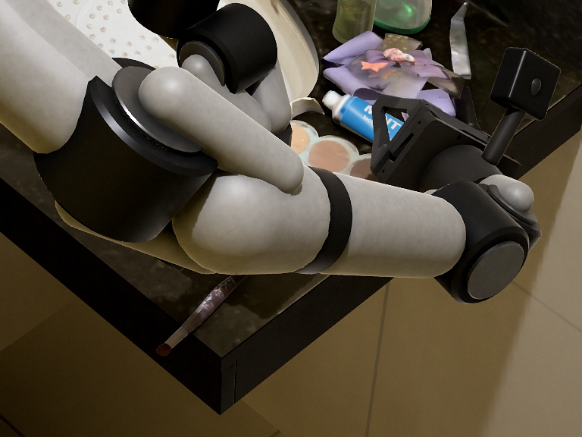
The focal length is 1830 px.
distance camera to the spot at pixel x=282, y=339: 1.45 m
the makeup brush at x=190, y=323 depth from viewpoint: 1.39 m
the blue toothpaste tube at x=346, y=114 z distance from camera: 1.54 m
the blue toothpaste tube at x=346, y=114 ↔ the spot at pixel x=514, y=249 distance: 0.38 m
the spot at pixel x=119, y=425 depth: 2.42 m
real distance the makeup brush at x=190, y=323 to the silvery flat bent strip at x=455, y=46: 0.40 m
